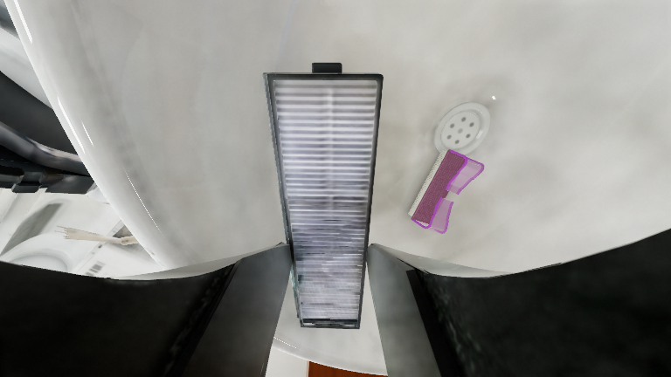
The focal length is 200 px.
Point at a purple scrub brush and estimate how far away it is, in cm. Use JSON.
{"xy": [437, 221], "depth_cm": 18.4}
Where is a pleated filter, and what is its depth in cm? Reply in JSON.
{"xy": [335, 215], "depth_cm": 9.4}
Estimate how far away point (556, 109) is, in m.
0.173
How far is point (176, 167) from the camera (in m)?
0.083
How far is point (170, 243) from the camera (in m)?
0.085
